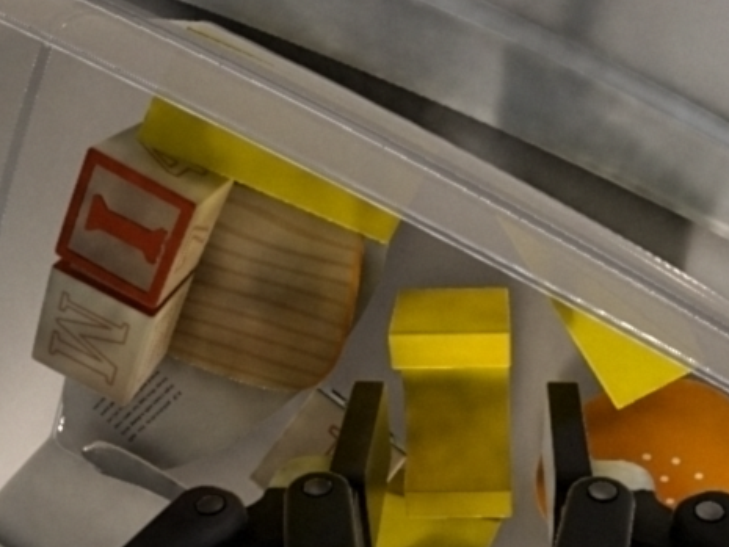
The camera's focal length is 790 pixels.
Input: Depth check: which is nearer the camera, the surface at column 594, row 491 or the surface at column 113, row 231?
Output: The surface at column 594, row 491
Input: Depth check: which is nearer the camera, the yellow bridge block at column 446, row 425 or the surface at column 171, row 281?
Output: The surface at column 171, row 281
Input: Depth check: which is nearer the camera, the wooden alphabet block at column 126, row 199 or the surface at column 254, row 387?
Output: The wooden alphabet block at column 126, row 199
